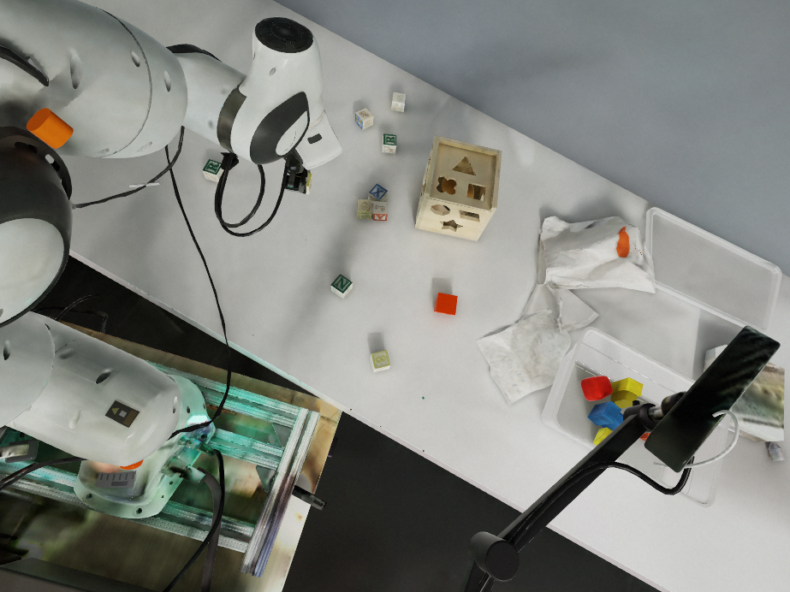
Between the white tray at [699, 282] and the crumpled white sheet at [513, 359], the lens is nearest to the crumpled white sheet.
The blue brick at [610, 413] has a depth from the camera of 85.9 cm.
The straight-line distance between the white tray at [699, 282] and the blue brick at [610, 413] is 43.7 cm.
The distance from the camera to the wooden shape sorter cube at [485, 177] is 93.9 cm.
